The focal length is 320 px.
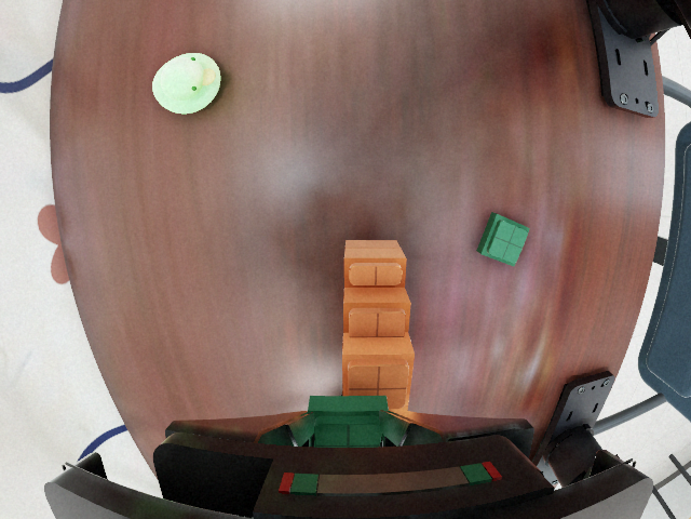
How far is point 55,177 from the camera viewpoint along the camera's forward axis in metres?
0.210

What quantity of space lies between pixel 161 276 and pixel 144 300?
34mm

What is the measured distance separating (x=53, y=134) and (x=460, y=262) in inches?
15.09

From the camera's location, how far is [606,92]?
0.565ft

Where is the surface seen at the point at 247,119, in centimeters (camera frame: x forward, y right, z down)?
(20.0, -6.8, -9.7)

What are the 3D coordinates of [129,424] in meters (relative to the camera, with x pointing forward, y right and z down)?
(0.297, -0.268, 0.204)

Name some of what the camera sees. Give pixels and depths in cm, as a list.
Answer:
- orange brick [392,360]: 13.2 cm
- green toy duck [197,82]: 15.8 cm

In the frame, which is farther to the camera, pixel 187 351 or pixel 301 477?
pixel 187 351

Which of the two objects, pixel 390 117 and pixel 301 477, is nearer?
pixel 301 477

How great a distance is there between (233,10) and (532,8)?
0.750 feet

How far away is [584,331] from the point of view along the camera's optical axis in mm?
246

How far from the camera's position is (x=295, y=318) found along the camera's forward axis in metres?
0.244

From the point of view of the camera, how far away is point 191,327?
249 mm

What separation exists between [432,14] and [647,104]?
0.203m

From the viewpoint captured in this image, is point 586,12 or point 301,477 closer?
point 301,477

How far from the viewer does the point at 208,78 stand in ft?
0.534

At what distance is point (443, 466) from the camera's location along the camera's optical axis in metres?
0.043

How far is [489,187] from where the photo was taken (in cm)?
21.1
